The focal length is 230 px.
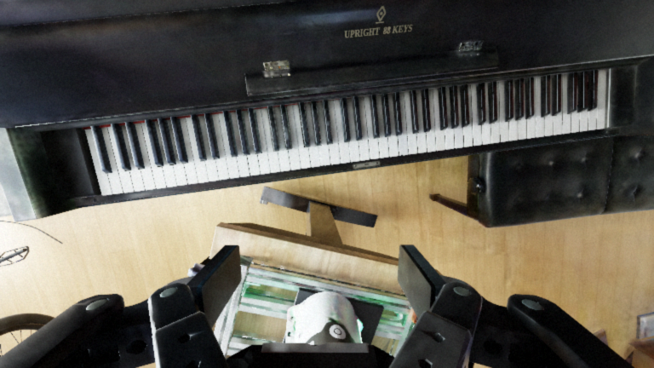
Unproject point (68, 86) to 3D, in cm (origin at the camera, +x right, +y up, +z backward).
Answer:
(-42.4, 16.0, -37.6)

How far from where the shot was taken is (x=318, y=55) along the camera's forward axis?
0.394m

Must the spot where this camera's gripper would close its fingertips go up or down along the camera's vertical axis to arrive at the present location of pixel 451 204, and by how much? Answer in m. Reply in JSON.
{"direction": "down", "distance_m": 0.062}

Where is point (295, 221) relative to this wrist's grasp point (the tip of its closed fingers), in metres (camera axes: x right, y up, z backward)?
(-0.178, -0.178, -1.202)

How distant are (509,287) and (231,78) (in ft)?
6.564

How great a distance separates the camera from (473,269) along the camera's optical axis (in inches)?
58.67

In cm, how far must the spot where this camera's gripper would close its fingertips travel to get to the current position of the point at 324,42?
36.5

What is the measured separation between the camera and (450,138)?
0.556m

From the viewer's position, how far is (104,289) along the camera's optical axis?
1314mm

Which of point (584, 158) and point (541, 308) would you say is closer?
point (541, 308)

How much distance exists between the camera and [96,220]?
124.7 cm

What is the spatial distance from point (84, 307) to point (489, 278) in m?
1.931

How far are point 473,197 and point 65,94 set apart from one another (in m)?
1.250

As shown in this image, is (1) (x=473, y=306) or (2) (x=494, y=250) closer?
(1) (x=473, y=306)

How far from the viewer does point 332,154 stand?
538 millimetres

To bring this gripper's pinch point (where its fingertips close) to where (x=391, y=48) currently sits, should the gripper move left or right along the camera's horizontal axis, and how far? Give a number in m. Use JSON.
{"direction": "right", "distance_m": 0.116}

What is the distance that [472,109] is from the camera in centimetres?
55.2

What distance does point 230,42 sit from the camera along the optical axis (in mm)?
359

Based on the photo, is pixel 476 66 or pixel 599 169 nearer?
pixel 476 66

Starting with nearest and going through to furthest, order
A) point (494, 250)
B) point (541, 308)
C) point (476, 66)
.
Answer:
point (541, 308)
point (476, 66)
point (494, 250)

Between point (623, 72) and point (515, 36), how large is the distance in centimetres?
41.1

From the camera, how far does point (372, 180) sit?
52.54 inches

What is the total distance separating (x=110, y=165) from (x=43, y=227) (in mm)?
1298

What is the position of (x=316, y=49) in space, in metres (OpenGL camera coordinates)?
(-0.018, 0.226, -0.386)

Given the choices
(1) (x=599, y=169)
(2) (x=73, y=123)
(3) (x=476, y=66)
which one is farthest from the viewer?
(1) (x=599, y=169)

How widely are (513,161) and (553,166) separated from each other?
0.182 metres

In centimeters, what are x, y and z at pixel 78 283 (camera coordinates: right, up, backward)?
(-140.7, -56.2, -129.7)
